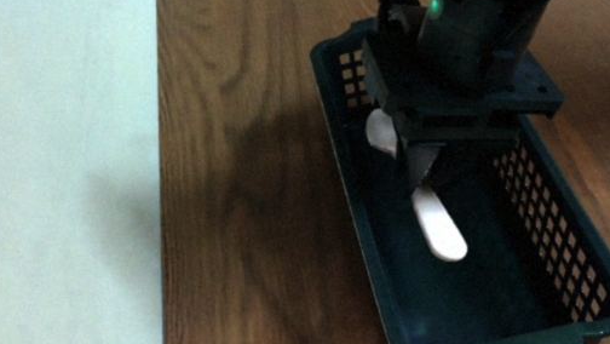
depth difference (the spot at pixel (217, 124) farther than the pale pink spoon seen at (435, 225)) = 22 centimetres
the spot at pixel (73, 258) depth from viewpoint = 34 centimetres
extra camera distance the spot at pixel (297, 215) compared to the spot at pixel (75, 16) = 8 centimetres
camera range to the spot at pixel (363, 21) = 53 centimetres
the spot at pixel (524, 72) vs the spot at pixel (274, 82) farther = the spot at pixel (274, 82)
